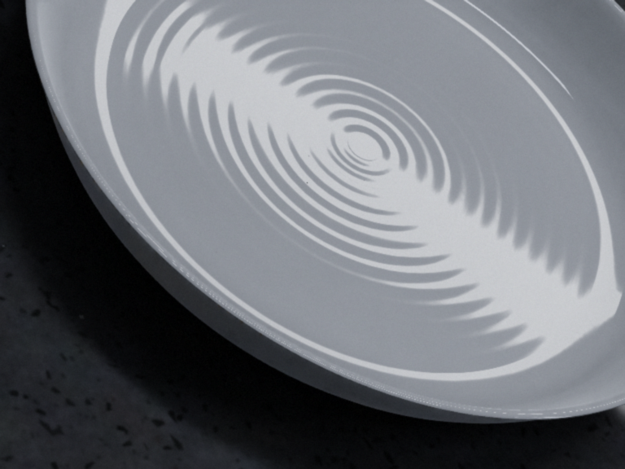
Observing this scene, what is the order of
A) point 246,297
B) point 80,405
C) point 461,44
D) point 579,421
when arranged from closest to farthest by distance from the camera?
point 80,405 → point 246,297 → point 579,421 → point 461,44

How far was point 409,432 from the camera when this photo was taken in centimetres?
38.4

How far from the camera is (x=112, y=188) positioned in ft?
1.261

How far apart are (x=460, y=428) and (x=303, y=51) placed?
108 millimetres

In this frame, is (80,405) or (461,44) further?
(461,44)

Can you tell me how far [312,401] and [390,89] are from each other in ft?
0.336

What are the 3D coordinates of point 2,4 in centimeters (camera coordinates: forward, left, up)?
(41.5, 7.3, 5.4)

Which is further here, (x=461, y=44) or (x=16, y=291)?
(x=461, y=44)

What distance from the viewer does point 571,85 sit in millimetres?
477

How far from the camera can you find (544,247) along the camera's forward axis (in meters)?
0.434

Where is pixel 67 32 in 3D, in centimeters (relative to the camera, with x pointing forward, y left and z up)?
(40.7, 5.6, 4.6)

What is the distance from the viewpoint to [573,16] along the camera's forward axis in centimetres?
47.9

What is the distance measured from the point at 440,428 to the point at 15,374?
9.6cm

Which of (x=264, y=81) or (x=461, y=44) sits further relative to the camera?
(x=461, y=44)

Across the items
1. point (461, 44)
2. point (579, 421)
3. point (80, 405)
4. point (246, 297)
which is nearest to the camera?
point (80, 405)

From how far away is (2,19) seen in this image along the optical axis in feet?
1.350

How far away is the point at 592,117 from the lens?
472 millimetres

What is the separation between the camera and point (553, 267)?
0.431 metres

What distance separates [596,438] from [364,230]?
0.072 meters

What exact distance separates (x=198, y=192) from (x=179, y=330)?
0.120ft

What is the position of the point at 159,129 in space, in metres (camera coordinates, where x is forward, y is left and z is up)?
(0.403, 0.035, 0.024)

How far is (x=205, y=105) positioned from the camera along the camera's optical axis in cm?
41.5

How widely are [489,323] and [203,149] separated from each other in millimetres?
77
